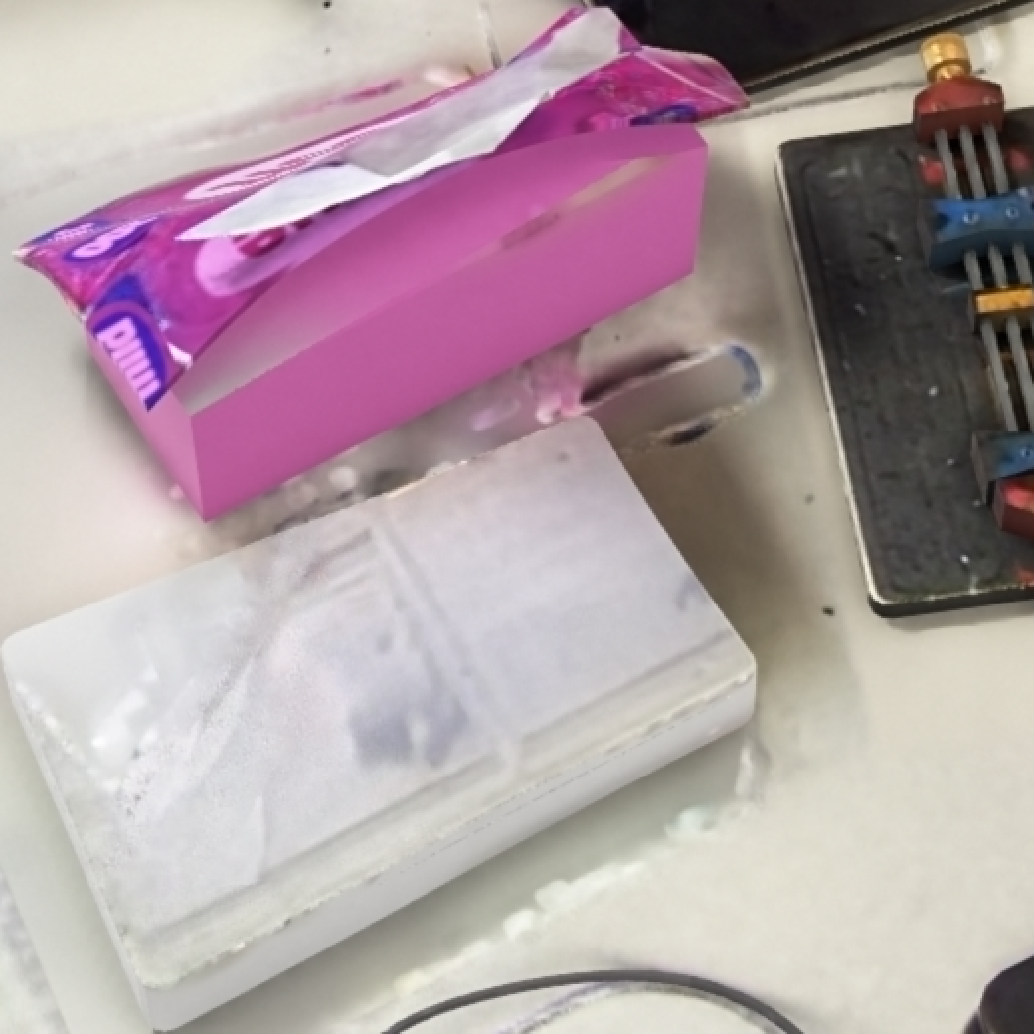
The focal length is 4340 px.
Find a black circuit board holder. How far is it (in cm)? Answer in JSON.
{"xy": [939, 378], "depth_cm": 131.1}
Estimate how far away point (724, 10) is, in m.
1.384
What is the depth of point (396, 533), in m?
1.244
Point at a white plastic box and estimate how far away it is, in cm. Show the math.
Pixel: (317, 694)
Edges: (71, 840), (697, 578)
Apparent size = sqrt((697 - 71)^2 + (840 - 578)^2) = 679 px
True size ≈ 18.8 cm
Distance from the camera = focal length * true size / apparent size = 4340 * 18.8 / 679 = 120.2 cm
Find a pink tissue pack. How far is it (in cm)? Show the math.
Pixel: (440, 285)
Edges: (111, 384), (729, 75)
Apparent size = sqrt((729 - 111)^2 + (384 - 75)^2) = 691 px
True size ≈ 19.9 cm
Distance from the camera = focal length * true size / apparent size = 4340 * 19.9 / 691 = 125.0 cm
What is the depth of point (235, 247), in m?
1.223
